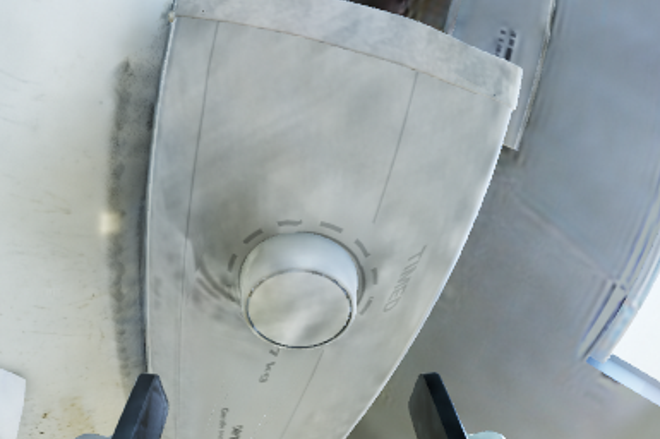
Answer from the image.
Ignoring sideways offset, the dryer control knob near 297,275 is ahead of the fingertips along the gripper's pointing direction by 4.0 cm.
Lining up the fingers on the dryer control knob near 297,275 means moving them 0.4 cm to the right and 1.7 cm up.
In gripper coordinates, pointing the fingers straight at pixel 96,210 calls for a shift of 12.6 cm to the left and 2.1 cm up.
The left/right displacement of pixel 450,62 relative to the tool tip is 7.2 cm to the right.
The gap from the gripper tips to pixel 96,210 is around 16.1 cm.
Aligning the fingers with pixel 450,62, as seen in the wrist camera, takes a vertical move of 10.9 cm up.
